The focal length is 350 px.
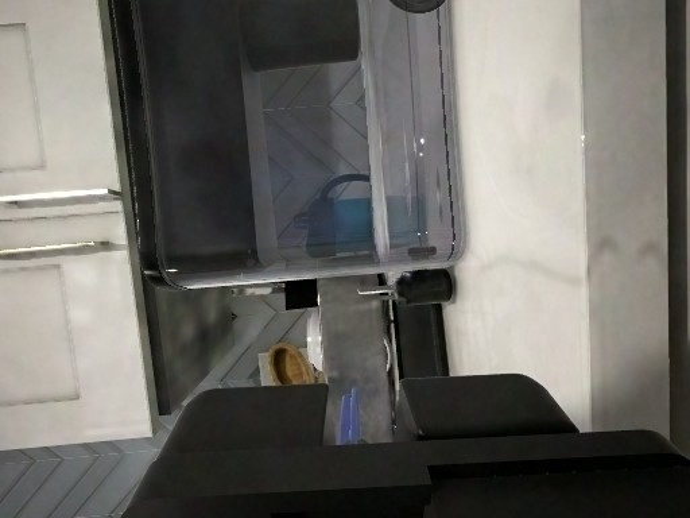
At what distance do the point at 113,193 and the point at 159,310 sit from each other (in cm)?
16.4

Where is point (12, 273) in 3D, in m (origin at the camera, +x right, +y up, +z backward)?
(-0.425, -0.018, -0.448)

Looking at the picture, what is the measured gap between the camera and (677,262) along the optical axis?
16.9 centimetres

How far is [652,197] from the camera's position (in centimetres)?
14.7

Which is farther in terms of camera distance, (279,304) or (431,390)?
(279,304)

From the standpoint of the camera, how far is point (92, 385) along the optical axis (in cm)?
45.5

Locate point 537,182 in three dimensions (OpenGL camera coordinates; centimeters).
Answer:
(9.9, 3.9, -18.0)

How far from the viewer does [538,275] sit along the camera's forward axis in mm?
185

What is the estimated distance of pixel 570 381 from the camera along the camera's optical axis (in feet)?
0.54

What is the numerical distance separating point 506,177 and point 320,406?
0.675 feet

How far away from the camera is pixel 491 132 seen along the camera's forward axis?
0.23 meters

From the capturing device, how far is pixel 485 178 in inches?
9.43

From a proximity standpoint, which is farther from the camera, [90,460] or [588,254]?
[90,460]

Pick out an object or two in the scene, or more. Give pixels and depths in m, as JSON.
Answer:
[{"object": "dispenser cover", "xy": [148, 207], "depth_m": 0.271}]

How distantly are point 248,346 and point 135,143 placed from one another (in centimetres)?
60.0

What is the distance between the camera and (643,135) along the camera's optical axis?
14.5 centimetres

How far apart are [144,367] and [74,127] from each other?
312 millimetres

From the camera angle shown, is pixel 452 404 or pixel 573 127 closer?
pixel 452 404
